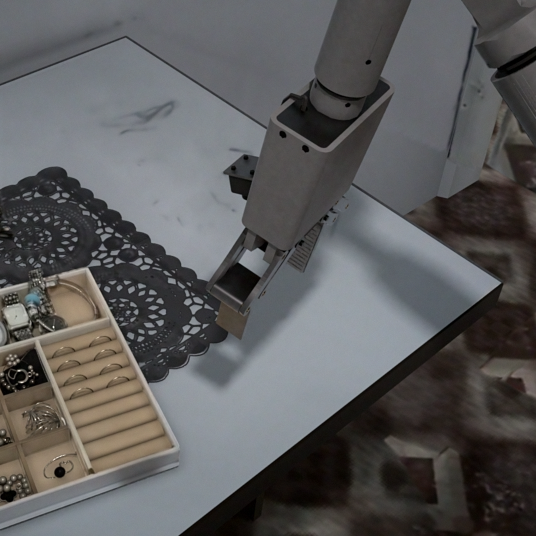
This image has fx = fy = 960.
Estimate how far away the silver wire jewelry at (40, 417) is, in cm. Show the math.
Real size: about 2.4 cm
Opposite edges: (27, 422), (56, 412)
Apparent size = sqrt((56 - 27)^2 + (422 - 412)^2) = 31 px
Distance = focal length * real size / apparent size = 960 * 2.4 / 31 = 74.3 cm
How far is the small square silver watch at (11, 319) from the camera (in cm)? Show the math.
Real size: about 2.1 cm
Opposite edges: (4, 323), (26, 312)
Apparent size = sqrt((26 - 4)^2 + (323 - 312)^2) = 25 px
Distance = focal length * real size / apparent size = 960 * 2.1 / 25 = 80.6 cm
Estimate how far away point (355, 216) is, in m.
1.008
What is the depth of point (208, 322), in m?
0.876
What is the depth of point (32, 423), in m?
0.761
